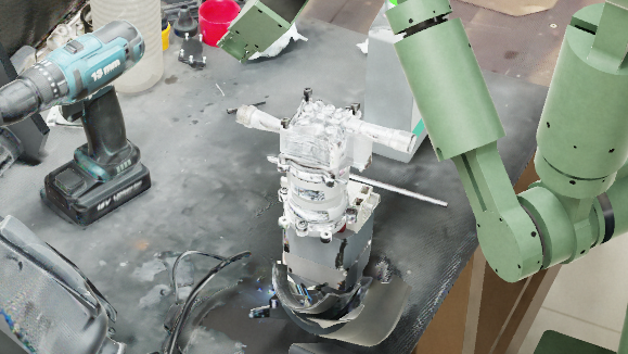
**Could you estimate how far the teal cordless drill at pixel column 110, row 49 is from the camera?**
5.5 feet

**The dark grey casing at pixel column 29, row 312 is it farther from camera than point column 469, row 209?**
No

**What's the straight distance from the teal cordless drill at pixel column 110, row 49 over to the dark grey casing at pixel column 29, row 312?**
1.0 feet

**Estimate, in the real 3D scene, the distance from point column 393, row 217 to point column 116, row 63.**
1.1 feet

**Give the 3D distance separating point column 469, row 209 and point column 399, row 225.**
0.3 feet

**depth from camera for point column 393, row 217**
5.8 feet

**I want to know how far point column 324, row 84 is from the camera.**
6.4 feet

